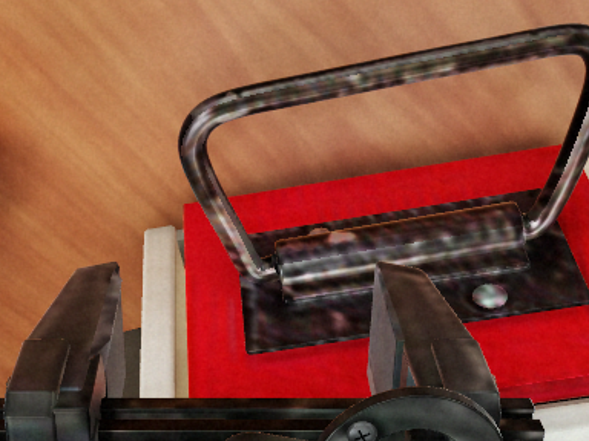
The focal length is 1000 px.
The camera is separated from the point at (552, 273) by 256mm.
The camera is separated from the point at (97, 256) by 312mm.
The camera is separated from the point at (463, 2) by 268mm.
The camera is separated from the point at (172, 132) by 285mm.
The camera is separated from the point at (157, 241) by 300mm.
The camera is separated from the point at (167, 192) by 298mm.
